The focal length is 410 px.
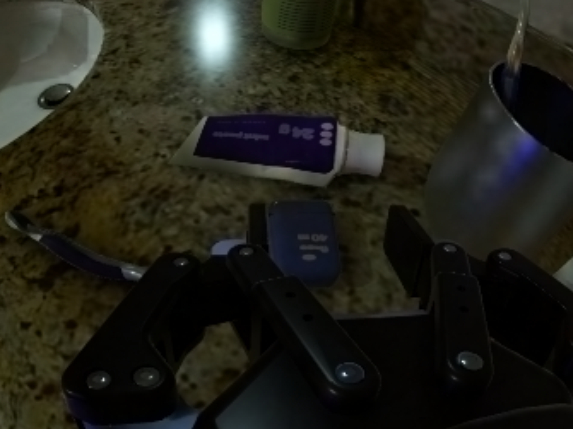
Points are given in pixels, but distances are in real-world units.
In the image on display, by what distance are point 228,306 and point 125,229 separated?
0.455 feet

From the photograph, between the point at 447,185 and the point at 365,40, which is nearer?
the point at 447,185

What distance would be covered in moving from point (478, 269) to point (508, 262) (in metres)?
0.011

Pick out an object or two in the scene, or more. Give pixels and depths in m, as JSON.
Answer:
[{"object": "purple toothpaste tube", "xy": [223, 141], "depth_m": 0.268}]

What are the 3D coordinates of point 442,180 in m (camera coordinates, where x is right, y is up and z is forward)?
(0.085, 0.018, 0.214)

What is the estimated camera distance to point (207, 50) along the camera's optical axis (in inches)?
13.53

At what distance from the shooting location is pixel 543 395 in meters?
0.071

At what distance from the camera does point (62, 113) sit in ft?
0.924

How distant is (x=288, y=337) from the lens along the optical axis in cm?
8.2

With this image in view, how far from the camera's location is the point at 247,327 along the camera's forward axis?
0.122 meters

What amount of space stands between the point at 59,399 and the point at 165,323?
131mm

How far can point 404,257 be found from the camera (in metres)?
0.149

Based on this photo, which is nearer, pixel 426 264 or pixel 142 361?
pixel 142 361

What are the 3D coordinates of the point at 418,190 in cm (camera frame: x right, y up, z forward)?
(9.2, 1.6, 27.6)

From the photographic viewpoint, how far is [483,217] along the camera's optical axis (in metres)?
0.193

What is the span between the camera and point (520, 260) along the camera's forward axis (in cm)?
11.9

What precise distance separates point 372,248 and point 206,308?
5.89 inches

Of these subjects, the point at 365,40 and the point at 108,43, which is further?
the point at 365,40
